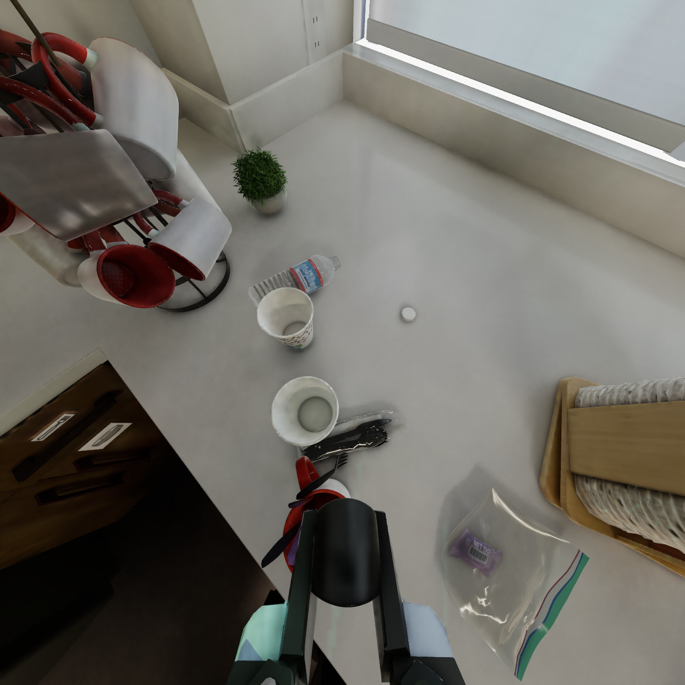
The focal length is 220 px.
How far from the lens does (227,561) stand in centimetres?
98.9

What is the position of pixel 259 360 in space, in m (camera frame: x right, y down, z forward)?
(-0.162, 0.035, 0.427)

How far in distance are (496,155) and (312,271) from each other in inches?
24.92

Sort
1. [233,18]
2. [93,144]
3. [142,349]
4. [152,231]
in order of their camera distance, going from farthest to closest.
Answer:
[233,18] > [142,349] > [152,231] > [93,144]

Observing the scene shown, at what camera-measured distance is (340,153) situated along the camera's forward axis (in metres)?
0.654

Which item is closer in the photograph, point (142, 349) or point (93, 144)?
point (93, 144)

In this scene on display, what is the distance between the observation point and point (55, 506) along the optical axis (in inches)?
24.96

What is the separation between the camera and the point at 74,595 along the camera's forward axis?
805 mm

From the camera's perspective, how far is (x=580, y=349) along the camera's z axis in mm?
428

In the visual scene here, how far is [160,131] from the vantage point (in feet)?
0.892

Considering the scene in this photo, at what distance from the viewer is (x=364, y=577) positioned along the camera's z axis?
0.067 m

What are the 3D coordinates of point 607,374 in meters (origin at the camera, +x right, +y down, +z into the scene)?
(0.499, 0.061, 0.409)

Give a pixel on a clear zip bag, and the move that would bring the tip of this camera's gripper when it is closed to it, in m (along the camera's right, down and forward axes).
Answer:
(489,571), offset (0.195, 0.224, 0.193)

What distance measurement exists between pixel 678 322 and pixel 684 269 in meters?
0.159

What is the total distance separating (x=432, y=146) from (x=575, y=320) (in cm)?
62.6

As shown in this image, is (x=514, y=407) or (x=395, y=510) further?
(x=514, y=407)

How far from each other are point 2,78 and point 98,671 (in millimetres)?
1826

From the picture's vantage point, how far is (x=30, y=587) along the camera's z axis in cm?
74.5
